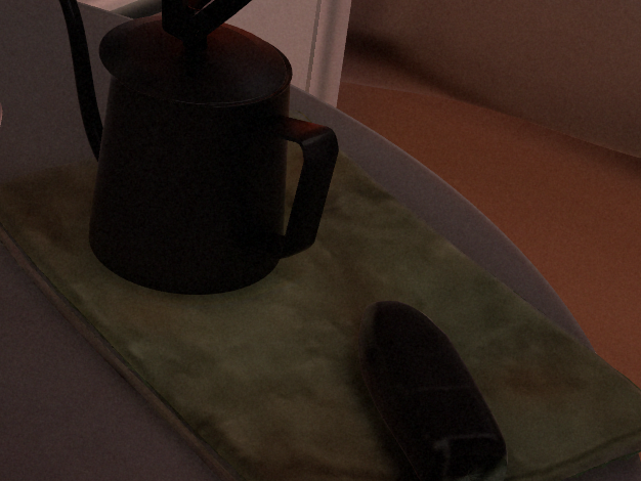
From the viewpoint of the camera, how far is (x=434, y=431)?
2.745ft

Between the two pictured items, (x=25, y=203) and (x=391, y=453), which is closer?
(x=391, y=453)

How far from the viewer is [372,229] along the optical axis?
3.273ft

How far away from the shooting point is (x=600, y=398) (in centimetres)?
90.6

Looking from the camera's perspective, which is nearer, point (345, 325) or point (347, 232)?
point (345, 325)

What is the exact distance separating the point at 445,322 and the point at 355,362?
50 millimetres

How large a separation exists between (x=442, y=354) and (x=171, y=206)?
0.12m

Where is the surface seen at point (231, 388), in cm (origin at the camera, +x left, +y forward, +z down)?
(3.4, 88.4, 5.6)

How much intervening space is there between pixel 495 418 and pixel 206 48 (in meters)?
0.19

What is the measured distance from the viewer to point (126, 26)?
0.94 metres

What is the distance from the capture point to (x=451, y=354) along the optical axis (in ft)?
2.88

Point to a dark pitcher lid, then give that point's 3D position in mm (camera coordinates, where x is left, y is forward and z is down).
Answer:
[201,79], at (46, 904, -62)

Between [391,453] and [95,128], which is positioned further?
[95,128]

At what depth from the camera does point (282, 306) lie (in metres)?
0.94

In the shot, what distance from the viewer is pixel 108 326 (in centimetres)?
91.2

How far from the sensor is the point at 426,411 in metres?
0.84

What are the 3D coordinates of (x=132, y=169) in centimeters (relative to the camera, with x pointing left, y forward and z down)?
(7.4, 91.8, -2.8)

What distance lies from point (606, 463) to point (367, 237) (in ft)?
0.55

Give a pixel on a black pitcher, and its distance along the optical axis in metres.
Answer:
[158,209], 0.919 metres
